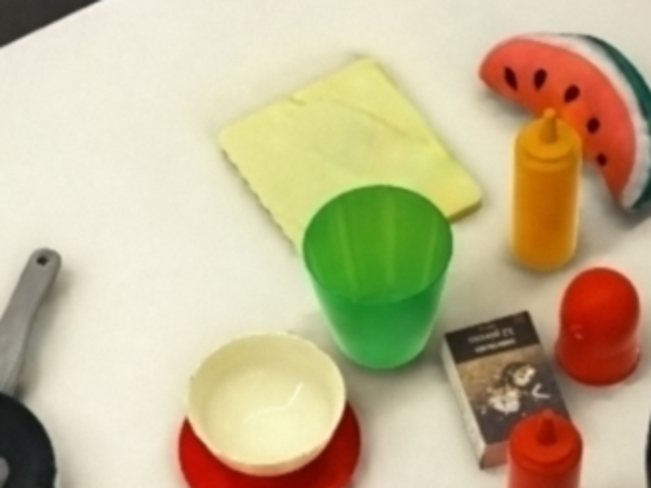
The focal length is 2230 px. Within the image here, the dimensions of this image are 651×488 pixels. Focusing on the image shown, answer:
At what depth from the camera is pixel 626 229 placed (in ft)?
4.07

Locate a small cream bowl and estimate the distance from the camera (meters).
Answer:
(290, 378), 1.173 meters

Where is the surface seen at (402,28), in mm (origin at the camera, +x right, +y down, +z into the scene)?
(45, -128, 1335)

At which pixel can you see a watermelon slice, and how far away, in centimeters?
(575, 77), 124.5 centimeters

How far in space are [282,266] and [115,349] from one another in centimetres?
10.4

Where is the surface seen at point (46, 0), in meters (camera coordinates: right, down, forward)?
(-0.207, -0.180, 1.656)

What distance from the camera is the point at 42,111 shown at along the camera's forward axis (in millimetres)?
1312

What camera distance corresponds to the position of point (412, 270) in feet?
3.94

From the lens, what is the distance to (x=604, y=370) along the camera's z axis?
117.0 cm

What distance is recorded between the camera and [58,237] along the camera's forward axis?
125.7 cm

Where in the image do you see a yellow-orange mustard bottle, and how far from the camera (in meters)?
[557,170], 1.156 meters

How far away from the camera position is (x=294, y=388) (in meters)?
1.17

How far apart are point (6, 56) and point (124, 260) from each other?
0.17 m

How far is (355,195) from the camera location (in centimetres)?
116.8

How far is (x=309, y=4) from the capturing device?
1.35m

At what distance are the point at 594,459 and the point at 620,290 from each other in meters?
0.09
